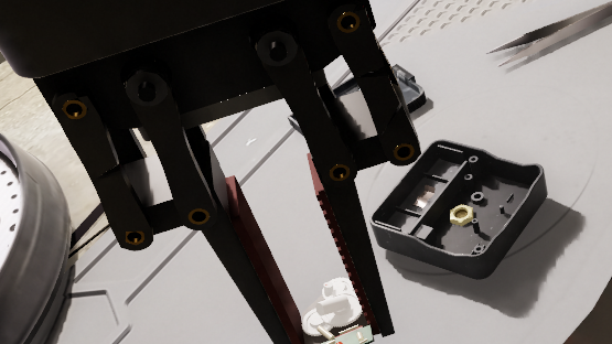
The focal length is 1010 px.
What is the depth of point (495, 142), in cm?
45.8
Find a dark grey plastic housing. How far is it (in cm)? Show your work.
Pixel: (464, 227)
Endpoints: (396, 184), (524, 227)
Span in the image = √((524 − 396)² + (227 − 184)²) = 135 px
Real span ≈ 5.9 cm
Depth = focal length × real span ÷ span in the image = 1010 × 5.9 ÷ 135 = 44.1 cm
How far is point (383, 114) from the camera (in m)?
0.282
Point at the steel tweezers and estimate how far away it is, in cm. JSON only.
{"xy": [564, 29], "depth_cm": 49.5}
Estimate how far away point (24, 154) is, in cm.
48.3
